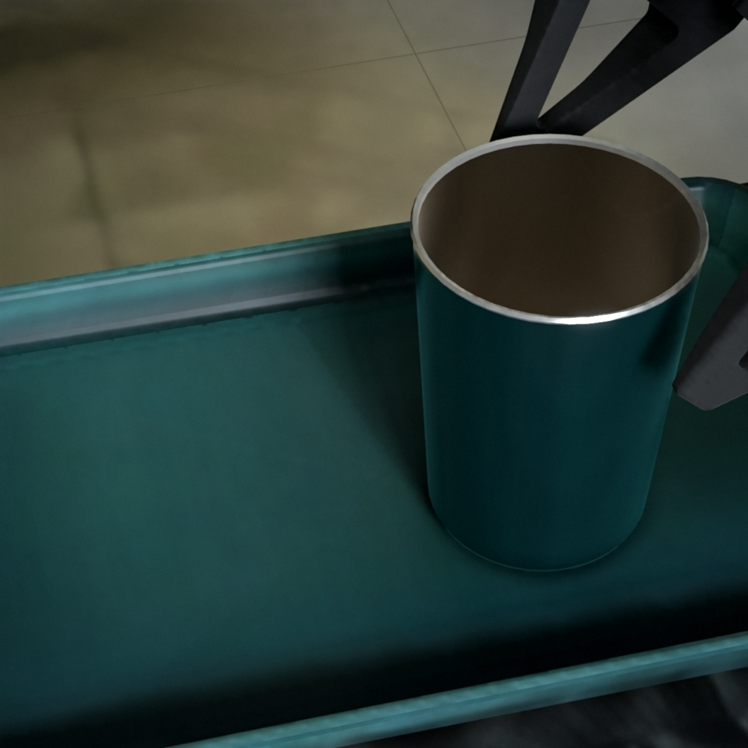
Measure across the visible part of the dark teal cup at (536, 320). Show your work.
Physical span ≈ 11.8 cm
Edges: (479, 556), (582, 136)
Apparent span = sqrt((582 - 479)^2 + (556 - 136)^2) = 432 px
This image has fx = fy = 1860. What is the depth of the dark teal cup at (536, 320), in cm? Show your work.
Depth = focal length * physical span / apparent span = 1860 * 11.8 / 432 = 50.8 cm
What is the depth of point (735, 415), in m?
0.562
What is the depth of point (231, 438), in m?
0.556
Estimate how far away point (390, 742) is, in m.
0.480
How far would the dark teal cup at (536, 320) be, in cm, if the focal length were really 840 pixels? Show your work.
Depth = focal length * physical span / apparent span = 840 * 11.8 / 432 = 22.9 cm
